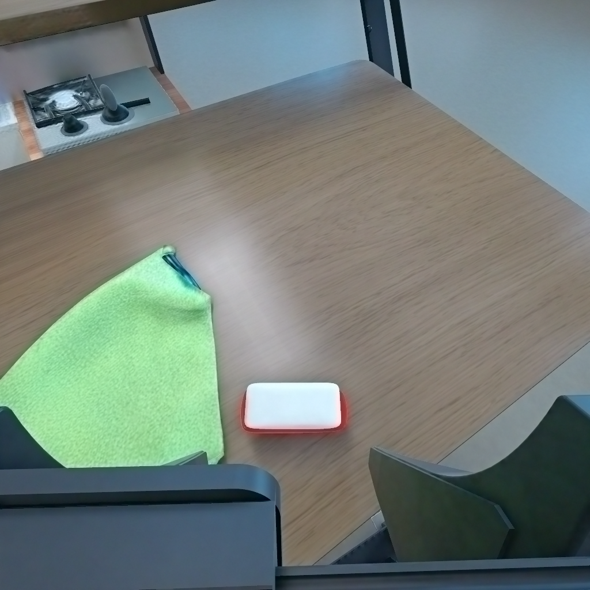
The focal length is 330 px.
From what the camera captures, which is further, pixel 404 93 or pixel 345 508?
pixel 404 93

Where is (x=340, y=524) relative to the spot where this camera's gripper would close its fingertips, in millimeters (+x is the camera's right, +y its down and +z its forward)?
(29, 57, 38)

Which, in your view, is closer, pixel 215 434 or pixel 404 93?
pixel 215 434

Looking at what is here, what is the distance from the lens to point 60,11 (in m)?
0.24

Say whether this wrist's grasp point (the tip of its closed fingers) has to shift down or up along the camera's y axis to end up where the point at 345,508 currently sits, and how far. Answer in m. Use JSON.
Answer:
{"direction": "down", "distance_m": 0.051}

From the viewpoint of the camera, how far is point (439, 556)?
0.09 metres

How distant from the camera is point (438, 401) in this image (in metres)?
0.22

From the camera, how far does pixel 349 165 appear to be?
1.125 ft

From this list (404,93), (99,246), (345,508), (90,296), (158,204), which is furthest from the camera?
(404,93)

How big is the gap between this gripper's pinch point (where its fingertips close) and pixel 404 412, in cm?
10.3

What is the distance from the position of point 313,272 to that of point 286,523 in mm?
174

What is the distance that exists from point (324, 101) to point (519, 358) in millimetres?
355

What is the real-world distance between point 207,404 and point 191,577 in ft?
0.66

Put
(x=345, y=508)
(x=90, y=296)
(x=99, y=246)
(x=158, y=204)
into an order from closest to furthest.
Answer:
(x=345, y=508), (x=90, y=296), (x=99, y=246), (x=158, y=204)

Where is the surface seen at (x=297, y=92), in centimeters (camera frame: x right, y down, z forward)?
(0.3, -25.7, 41.3)

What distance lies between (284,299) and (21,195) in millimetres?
282

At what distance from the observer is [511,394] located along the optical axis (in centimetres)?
22.4

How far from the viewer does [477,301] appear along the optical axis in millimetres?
261

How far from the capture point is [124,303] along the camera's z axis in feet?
0.82

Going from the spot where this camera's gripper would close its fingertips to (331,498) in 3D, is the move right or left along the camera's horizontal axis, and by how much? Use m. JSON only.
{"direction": "right", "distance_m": 0.024}

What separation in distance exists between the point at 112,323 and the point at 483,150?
0.41 meters

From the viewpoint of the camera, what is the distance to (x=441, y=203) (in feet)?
1.04

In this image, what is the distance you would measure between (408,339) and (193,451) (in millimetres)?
167

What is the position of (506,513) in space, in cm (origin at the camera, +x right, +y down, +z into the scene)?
(4.0, 4.1, 6.2)

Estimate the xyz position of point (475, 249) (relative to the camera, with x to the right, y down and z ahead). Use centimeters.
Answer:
(15.9, -4.0, 28.8)

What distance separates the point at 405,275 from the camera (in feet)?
0.90

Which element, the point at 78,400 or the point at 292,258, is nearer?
the point at 78,400
